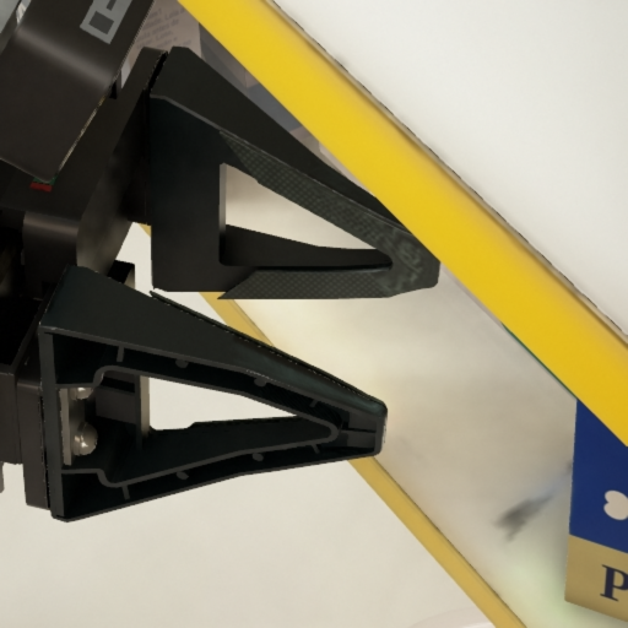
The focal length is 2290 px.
Q1. i need the depth for the spot at 92,505
A. 54.6 centimeters
B. 37.5 centimeters
A1. A.

Q2. Along the viewing direction, how far away is the spot at 158,455?
A. 54.0 centimeters
B. 100.9 centimeters
A2. A.

Q3. Check: the spot at 88,334 nearer than 100 centimeters to camera?
A. Yes
B. No
A3. A.

